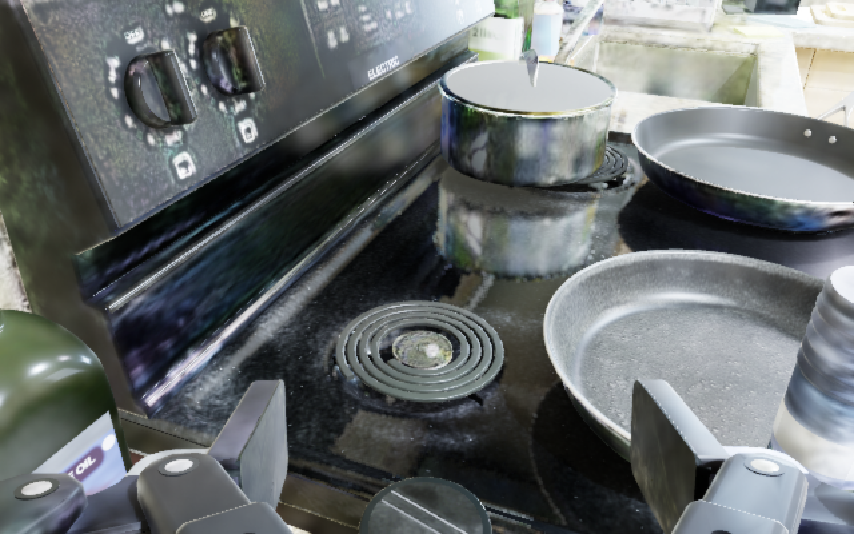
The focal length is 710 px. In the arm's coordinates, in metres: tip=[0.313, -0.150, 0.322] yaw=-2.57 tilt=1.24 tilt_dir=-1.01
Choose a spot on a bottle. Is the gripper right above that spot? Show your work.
Bottle: pixel (809, 450)
Going straight down, the gripper lands: below the image
Error right in the image ≈ 0.101 m
Error up in the image ≈ 0.023 m
Image right, in the arm's axes = (cos(yaw), sin(yaw)) = (cos(-2.57), sin(-2.57)) = (-0.841, -0.541)
Image up, in the arm's axes = (-sin(yaw), cos(yaw)) = (0.541, -0.841)
Move = error right × image right + error up × image up = 0.101 × (-0.841, -0.541) + 0.023 × (0.541, -0.841) = (-0.072, -0.074) m
Target = tip + move = (0.313, -0.150) + (-0.072, -0.074) = (0.241, -0.224) m
Length of the move = √((-0.072)² + (-0.074)²) = 0.103 m
Lined up (within 0.02 m)? 0.103 ≥ 0.02, so no
